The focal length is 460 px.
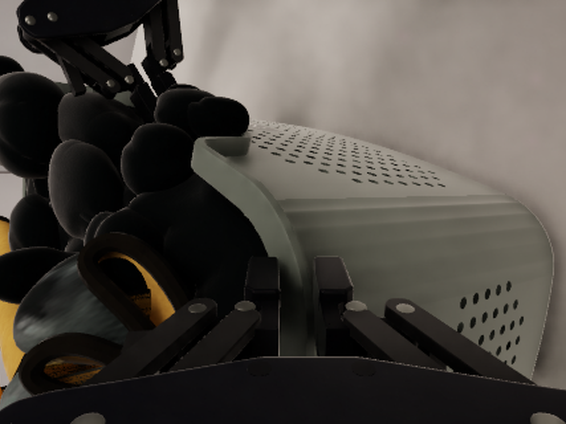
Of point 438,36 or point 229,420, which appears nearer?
point 229,420

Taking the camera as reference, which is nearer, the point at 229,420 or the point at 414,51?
the point at 229,420

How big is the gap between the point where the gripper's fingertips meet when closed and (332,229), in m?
0.026

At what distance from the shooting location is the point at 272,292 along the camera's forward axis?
0.342 ft

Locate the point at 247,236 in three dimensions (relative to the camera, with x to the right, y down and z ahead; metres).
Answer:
(-0.012, 0.008, 0.149)

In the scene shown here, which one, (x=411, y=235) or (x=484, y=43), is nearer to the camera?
(x=411, y=235)

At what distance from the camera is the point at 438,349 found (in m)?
0.086

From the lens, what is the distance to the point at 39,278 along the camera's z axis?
0.174 meters

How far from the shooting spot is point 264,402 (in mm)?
64

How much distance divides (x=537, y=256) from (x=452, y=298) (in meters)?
0.084

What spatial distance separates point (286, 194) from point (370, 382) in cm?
9.2

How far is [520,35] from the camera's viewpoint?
261 millimetres

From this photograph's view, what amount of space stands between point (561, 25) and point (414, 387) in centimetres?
25.0

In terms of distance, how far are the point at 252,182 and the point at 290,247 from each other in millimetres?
24

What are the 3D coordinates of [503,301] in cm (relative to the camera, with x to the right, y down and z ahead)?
(9.9, 4.0, 21.0)

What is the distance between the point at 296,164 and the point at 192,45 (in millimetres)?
413

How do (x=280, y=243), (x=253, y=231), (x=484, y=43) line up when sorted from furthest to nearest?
(x=484, y=43)
(x=253, y=231)
(x=280, y=243)

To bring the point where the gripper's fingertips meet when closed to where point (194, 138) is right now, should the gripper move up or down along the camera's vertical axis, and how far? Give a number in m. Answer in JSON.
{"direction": "up", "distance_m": 0.052}

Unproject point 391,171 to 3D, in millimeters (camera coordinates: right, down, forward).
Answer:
(55, -21, 237)

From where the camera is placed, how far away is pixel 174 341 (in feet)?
0.282

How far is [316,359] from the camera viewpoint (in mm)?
73

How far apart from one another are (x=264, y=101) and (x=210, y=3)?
0.517 feet

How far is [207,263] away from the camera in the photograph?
157 mm

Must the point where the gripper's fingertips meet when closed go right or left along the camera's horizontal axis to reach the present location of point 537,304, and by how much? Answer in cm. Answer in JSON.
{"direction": "right", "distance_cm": 12.7}

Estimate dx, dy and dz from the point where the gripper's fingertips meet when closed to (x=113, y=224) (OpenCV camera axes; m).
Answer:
(-0.067, -0.015, 0.043)

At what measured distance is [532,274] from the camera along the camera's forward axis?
0.230 m

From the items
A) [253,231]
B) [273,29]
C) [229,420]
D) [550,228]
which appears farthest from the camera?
[273,29]
